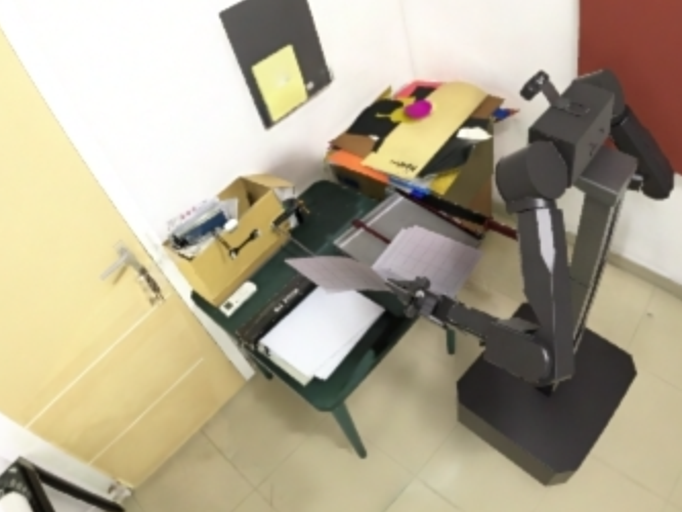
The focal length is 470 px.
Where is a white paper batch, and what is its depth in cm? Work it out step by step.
Position in the image: (304, 332)
Opposite edges: (282, 359), (355, 295)
Size in the image = √((355 - 282)² + (359 - 295)²) = 97 px
Physical size ≈ 31.1 cm
Distance from the camera = focal length · physical size / size in the image = 470 · 31.1 / 97 = 150.7 cm
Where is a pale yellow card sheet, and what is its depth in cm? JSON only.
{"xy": [408, 140], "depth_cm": 183.1}
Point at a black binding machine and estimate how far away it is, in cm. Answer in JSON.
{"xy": [277, 312], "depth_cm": 144.5}
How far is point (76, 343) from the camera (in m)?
1.530
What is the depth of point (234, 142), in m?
1.717
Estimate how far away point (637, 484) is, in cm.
139.3
